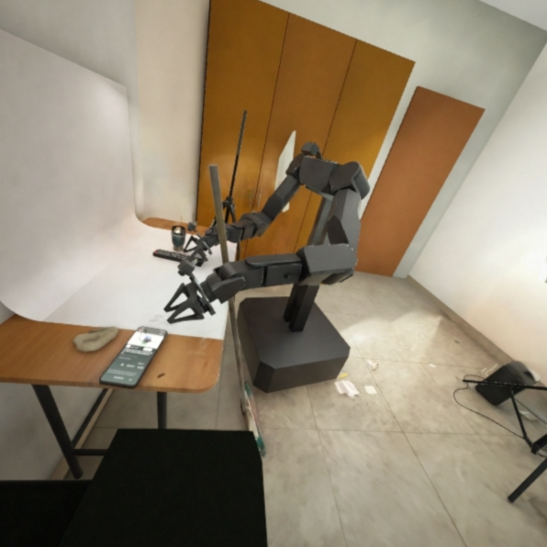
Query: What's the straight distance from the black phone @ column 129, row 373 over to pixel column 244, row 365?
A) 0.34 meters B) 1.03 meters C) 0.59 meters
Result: B
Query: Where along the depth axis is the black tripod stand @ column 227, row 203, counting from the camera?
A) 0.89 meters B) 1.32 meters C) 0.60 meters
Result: B
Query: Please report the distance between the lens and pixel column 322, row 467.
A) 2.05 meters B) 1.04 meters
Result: B
